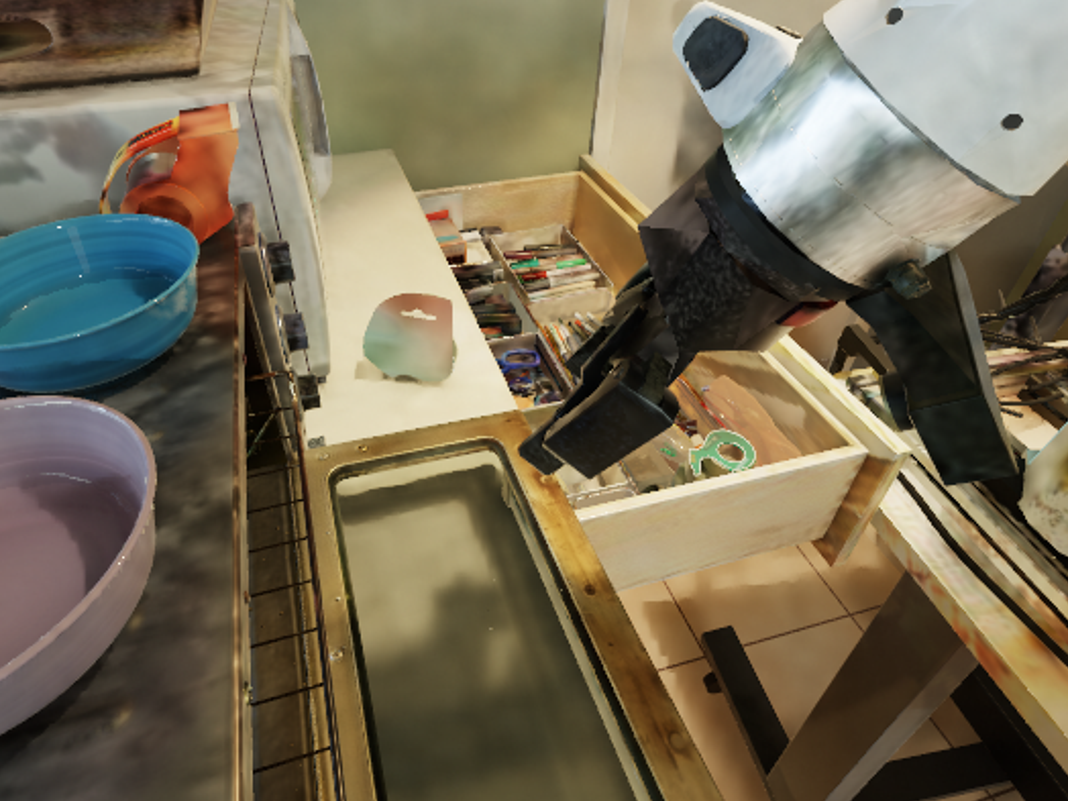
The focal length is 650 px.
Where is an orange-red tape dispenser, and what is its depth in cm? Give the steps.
Location: (162, 182)
Endpoints: (110, 166), (230, 175)
Size in the image = √((230 - 110)² + (175 - 166)²) = 120 px
Real size ≈ 6.5 cm
Distance from the camera = focal length × real size / size in the image = 650 × 6.5 / 120 = 35.2 cm
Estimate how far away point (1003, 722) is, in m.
1.077
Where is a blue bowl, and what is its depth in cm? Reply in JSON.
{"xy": [119, 270], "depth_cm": 35.4}
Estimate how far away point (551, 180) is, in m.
1.250
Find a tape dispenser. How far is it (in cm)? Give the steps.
Location: (414, 351)
Endpoints: (363, 338), (454, 338)
Size in the image = 454 - 363 = 91 px
Real size ≈ 9.4 cm
Distance from the camera = focal length × real size / size in the image = 650 × 9.4 / 91 = 67.1 cm
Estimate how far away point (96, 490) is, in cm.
23.6
